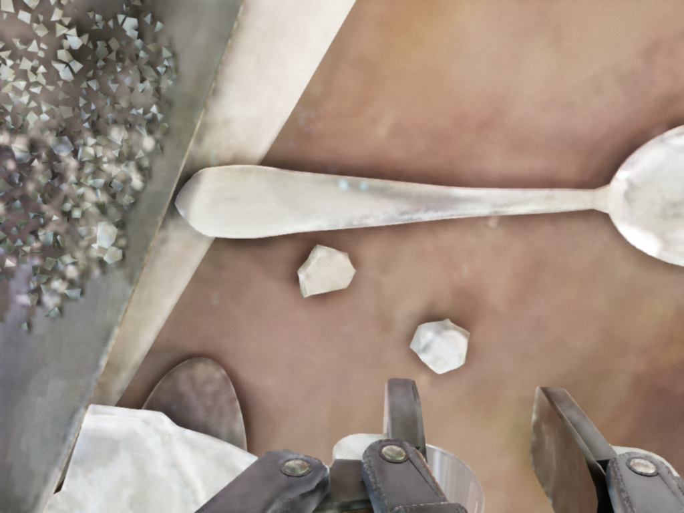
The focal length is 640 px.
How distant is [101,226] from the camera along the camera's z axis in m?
0.192

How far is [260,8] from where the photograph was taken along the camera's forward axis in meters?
0.193

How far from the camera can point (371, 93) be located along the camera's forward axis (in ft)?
0.651

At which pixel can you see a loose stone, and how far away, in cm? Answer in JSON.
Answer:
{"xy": [429, 344], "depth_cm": 20.6}

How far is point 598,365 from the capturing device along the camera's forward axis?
0.214 metres

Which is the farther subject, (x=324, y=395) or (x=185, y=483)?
(x=324, y=395)

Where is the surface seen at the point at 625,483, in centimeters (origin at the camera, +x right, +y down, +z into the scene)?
(5.0, 4.0, 11.4)

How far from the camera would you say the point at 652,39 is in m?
0.192

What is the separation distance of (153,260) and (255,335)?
0.042 meters

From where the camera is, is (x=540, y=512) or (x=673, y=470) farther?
(x=540, y=512)

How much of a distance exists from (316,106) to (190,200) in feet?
0.162

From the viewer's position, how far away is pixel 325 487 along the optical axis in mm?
114

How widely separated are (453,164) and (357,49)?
4.6 cm

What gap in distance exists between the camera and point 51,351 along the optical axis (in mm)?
196

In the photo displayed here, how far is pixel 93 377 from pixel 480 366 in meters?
0.123

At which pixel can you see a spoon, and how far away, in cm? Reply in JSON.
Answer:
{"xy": [640, 216], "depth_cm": 20.0}

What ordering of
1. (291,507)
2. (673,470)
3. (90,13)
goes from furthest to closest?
1. (90,13)
2. (673,470)
3. (291,507)

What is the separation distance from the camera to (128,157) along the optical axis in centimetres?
19.5

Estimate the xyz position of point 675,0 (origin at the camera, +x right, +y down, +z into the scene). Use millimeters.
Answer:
(99, -76, 190)
